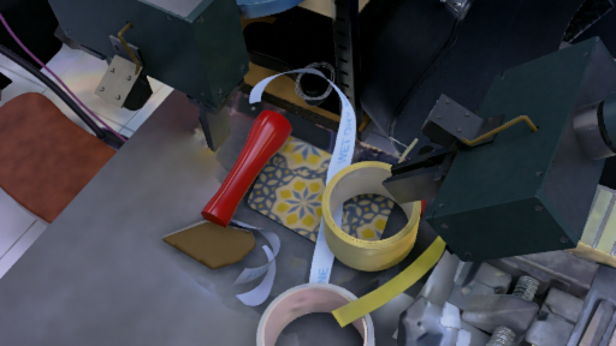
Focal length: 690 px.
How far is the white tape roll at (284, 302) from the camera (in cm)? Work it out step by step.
Real size ≈ 7.5 cm
Edge pixels: (257, 330), (337, 286)
Apparent size = √((337 - 257)² + (330 - 286)²) = 91 px
Distance from the camera = focal length × real size / apparent size = 690 × 7.5 / 91 = 56.9 cm
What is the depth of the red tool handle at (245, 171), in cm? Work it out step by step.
Real size ≈ 12.9 cm
Edge pixels: (215, 224), (280, 114)
Apparent size = √((280 - 215)² + (224 - 114)²) = 128 px
Distance from the camera = focal length × real size / apparent size = 690 × 12.9 / 128 = 69.5 cm
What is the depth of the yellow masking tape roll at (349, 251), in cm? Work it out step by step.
Real size ≈ 10.0 cm
Edge pixels: (371, 160), (371, 271)
Apparent size = 271 - 160 = 111 px
Distance from the camera = focal length × real size / apparent size = 690 × 10.0 / 111 = 62.2 cm
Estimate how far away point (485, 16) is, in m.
1.336
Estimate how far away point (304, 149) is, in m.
0.711
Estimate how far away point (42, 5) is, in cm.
191.4
